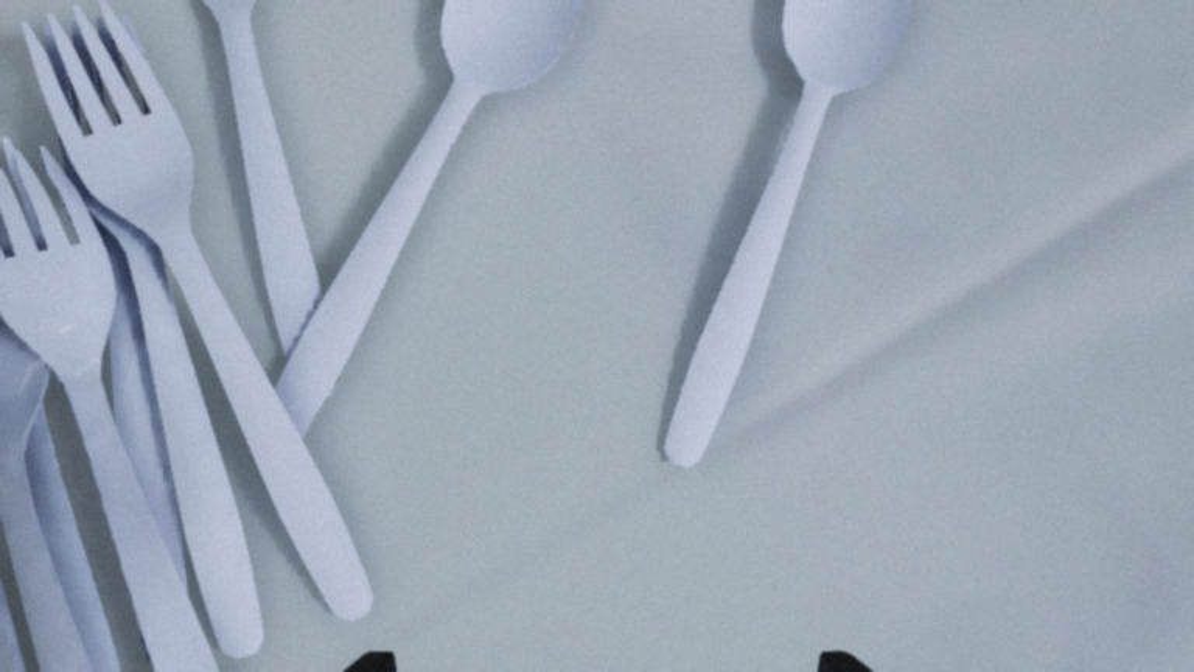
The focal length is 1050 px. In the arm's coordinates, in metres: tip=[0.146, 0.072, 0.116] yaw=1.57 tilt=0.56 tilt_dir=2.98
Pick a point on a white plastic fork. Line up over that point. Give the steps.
White plastic fork: at (271, 196)
Spot straight below the gripper: (543, 601)
Offset right in the image ≈ -0.064 m
Offset up in the image ≈ 0.092 m
Image right, in the arm's axes = (cos(yaw), sin(yaw)) = (cos(1.57), sin(1.57)) = (0.001, 1.000)
Image up, in the arm's axes = (-sin(yaw), cos(yaw)) = (-1.000, 0.001)
Move = offset right * image right + offset up * image up = -0.064 * (0.001, 1.000) + 0.092 * (-1.000, 0.001) = (-0.092, -0.064) m
Goal = tip + move = (0.146, 0.072) + (-0.092, -0.064) = (0.054, 0.008) m
Length of the move = sqrt((-0.092)^2 + (-0.064)^2) = 0.112 m
Lined up already (within 0.02 m)? 0.112 >= 0.02, so no
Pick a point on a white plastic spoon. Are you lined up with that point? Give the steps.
White plastic spoon: at (843, 49)
Spot straight below the gripper: (543, 601)
Offset right in the image ≈ 0.076 m
Offset up in the image ≈ 0.137 m
Image right, in the arm's axes = (cos(yaw), sin(yaw)) = (cos(1.57), sin(1.57)) = (0.001, 1.000)
Image up, in the arm's axes = (-sin(yaw), cos(yaw)) = (-1.000, 0.001)
Move = offset right * image right + offset up * image up = 0.076 * (0.001, 1.000) + 0.137 * (-1.000, 0.001) = (-0.137, 0.076) m
Goal = tip + move = (0.146, 0.072) + (-0.137, 0.076) = (0.009, 0.148) m
Length of the move = sqrt((-0.137)^2 + 0.076^2) = 0.157 m
Lined up (within 0.02 m)? 0.157 >= 0.02, so no
